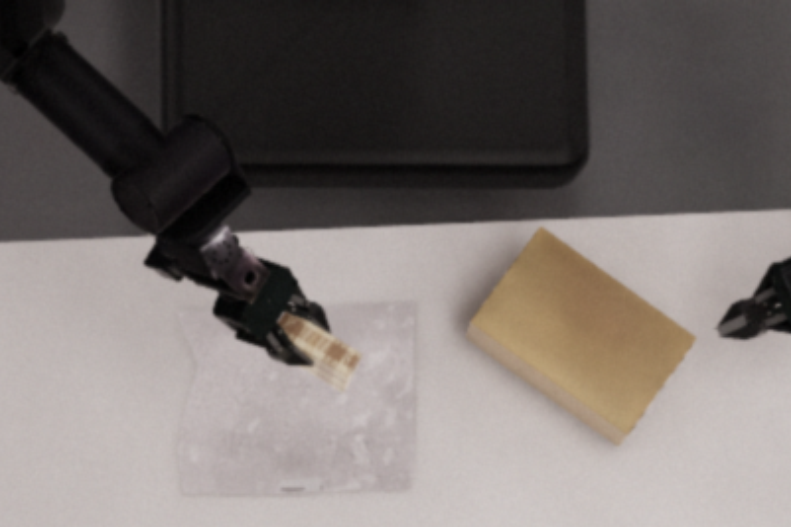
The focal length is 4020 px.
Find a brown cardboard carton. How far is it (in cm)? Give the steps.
Location: (608, 360)
Edge pixels: (500, 280), (658, 393)
Size in pixels = sqrt((658 - 500)^2 + (393 - 280)^2) = 194 px
True size: about 22.3 cm
Depth = focal length * true size / size in pixels = 4020 * 22.3 / 194 = 462.1 cm
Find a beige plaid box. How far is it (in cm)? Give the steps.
Location: (330, 356)
Edge pixels: (284, 331), (354, 374)
Size in pixels = sqrt((354 - 284)^2 + (374 - 331)^2) = 82 px
True size: about 9.2 cm
Depth = focal length * true size / size in pixels = 4020 * 9.2 / 82 = 451.0 cm
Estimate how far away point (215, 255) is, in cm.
431.1
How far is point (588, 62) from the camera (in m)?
5.39
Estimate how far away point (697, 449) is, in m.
4.71
